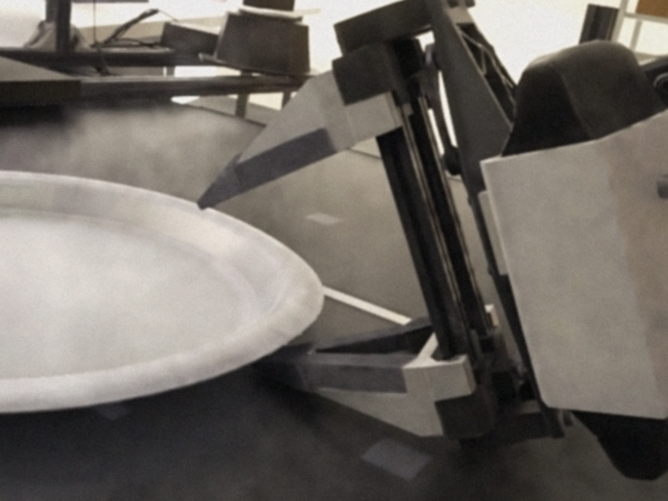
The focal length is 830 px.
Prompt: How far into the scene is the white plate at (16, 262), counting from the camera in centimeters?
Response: Roughly 38.4cm

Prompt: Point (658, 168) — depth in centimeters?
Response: Roughly 16.3cm

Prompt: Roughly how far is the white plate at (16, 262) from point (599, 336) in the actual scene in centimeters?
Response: Roughly 29.7cm

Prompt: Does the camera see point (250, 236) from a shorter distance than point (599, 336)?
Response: No

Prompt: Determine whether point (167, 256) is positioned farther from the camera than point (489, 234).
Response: Yes

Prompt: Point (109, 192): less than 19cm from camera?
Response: No

